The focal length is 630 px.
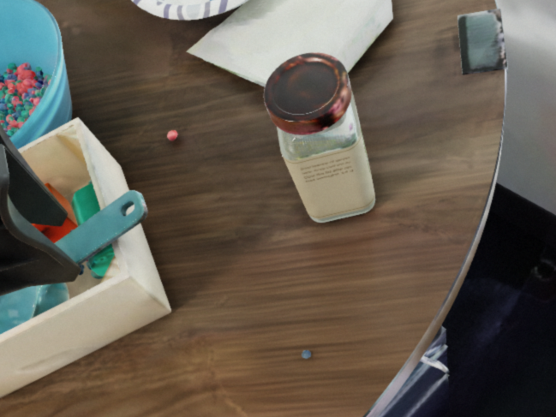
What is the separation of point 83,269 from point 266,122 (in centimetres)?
16.5

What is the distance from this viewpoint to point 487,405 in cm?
129.8

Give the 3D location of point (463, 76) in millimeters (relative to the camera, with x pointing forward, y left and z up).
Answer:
(432, -122, 86)

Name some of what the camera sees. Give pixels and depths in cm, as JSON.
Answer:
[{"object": "napkins", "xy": [350, 2], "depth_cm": 46.9}, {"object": "teal scoop", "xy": [109, 231], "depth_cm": 35.9}]

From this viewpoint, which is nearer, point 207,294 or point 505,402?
point 207,294

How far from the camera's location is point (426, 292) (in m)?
0.366

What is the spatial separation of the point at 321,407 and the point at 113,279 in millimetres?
138

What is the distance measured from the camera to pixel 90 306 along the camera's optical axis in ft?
1.168

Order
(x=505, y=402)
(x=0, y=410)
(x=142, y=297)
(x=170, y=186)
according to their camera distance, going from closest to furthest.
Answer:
(x=142, y=297) < (x=0, y=410) < (x=170, y=186) < (x=505, y=402)

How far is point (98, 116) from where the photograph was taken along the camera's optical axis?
0.503 meters

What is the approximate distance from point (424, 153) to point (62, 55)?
262 millimetres

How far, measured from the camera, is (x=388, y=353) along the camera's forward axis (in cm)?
35.4

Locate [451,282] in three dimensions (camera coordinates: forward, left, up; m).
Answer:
(0.365, -0.099, -0.044)

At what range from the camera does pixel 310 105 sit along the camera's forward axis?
0.318 m

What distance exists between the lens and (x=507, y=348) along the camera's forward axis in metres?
1.346

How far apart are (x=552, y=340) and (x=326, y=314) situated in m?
1.124

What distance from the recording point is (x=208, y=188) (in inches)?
17.36

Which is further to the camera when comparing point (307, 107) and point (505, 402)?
point (505, 402)
